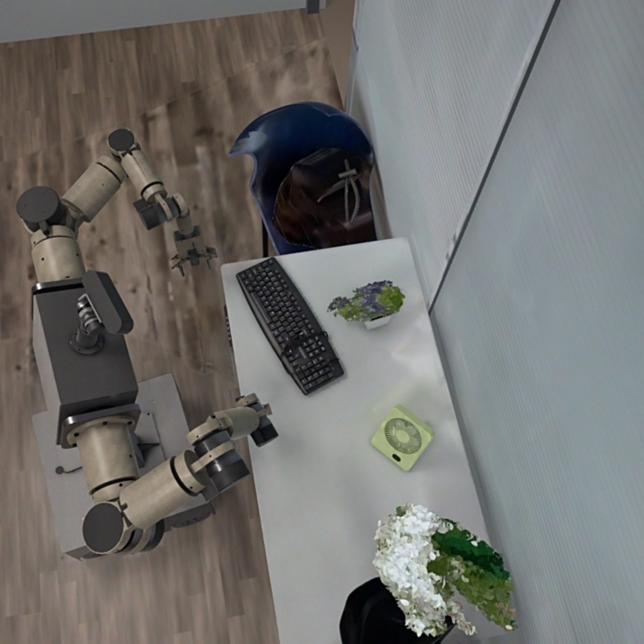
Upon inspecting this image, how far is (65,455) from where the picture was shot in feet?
8.743

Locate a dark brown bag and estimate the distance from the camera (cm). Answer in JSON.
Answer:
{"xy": [324, 201], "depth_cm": 278.4}

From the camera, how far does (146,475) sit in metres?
1.623

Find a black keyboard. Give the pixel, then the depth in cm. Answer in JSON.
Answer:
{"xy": [273, 312], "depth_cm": 234.6}

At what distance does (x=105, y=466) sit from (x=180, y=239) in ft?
2.371

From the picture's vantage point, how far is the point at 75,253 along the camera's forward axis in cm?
196.0

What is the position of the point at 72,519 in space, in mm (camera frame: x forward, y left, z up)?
(2581, 832, -658)

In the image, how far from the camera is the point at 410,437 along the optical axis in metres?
2.141

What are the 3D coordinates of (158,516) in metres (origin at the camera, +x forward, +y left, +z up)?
(1.611, 0.340, -0.403)

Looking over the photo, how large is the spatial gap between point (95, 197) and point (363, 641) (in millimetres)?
1330

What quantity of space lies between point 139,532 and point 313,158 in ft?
5.203

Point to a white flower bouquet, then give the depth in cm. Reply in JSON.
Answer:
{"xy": [445, 549], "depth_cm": 183.2}

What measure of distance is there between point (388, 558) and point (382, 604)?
12.4cm

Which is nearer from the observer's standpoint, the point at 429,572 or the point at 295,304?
the point at 429,572

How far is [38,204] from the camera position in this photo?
1962mm

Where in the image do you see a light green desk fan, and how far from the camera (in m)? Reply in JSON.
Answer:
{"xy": [397, 438], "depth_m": 2.154}

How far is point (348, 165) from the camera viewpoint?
2.776 m

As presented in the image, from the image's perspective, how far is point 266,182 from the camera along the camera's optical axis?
2969 mm

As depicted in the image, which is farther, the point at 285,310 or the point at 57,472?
the point at 57,472

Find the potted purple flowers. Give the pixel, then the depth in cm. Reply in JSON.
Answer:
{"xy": [381, 309], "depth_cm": 223.8}

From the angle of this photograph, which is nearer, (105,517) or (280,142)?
(105,517)

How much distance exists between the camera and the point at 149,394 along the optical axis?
9.070 ft
